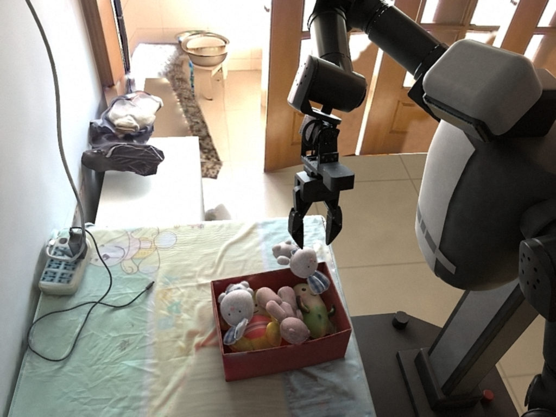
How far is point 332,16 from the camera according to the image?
925 mm

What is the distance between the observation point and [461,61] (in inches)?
27.13

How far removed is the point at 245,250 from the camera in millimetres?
1309

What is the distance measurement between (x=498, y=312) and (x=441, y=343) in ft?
1.110

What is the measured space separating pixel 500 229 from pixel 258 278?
56.5 centimetres

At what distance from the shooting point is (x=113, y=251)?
1.279 m

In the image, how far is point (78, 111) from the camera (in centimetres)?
163.5

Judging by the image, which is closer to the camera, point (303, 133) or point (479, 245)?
point (479, 245)

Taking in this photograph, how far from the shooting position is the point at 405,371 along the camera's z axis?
60.88 inches

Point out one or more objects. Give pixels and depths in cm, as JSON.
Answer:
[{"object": "dark charging cable", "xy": [39, 354], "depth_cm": 104.5}, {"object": "pink plush bear", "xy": [288, 321], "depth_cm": 97.9}, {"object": "power cord", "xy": [58, 122], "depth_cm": 97.7}, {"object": "white plush rabbit", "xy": [302, 259], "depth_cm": 104.0}]

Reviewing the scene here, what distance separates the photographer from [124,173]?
1.767m

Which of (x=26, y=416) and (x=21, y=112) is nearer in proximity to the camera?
(x=26, y=416)

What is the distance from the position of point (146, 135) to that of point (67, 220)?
0.524m

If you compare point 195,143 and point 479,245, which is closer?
point 479,245

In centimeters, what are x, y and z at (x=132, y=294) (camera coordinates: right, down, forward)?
(-37.4, 22.0, 118.8)

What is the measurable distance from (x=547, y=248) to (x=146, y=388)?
2.753ft

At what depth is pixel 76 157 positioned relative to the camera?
5.211 feet

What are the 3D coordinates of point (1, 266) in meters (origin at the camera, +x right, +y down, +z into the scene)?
(-0.602, 0.126, 1.007)
